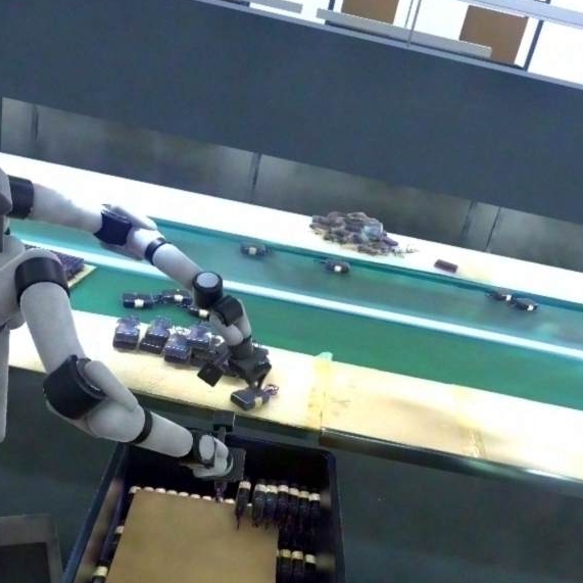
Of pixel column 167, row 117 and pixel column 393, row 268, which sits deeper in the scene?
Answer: Pixel column 393, row 268.
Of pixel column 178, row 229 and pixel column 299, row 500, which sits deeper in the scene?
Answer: Pixel column 178, row 229.
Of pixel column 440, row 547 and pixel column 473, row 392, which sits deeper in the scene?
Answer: Pixel column 440, row 547.
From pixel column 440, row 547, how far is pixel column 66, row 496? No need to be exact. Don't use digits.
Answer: One hundred twenty-seven centimetres.
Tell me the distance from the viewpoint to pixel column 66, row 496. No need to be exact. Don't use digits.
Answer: Two hundred thirty-four centimetres.
